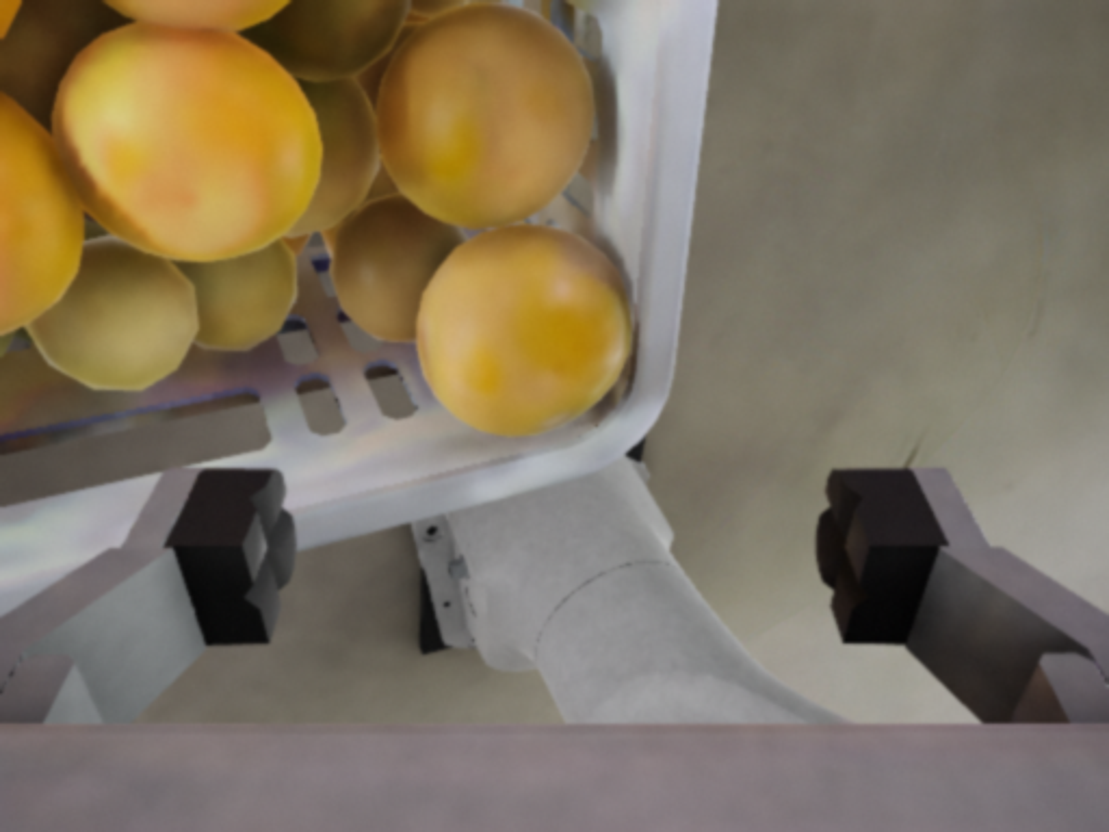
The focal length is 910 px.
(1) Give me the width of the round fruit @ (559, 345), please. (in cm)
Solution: About 6.3cm
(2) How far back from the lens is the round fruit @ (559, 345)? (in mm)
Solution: About 255mm
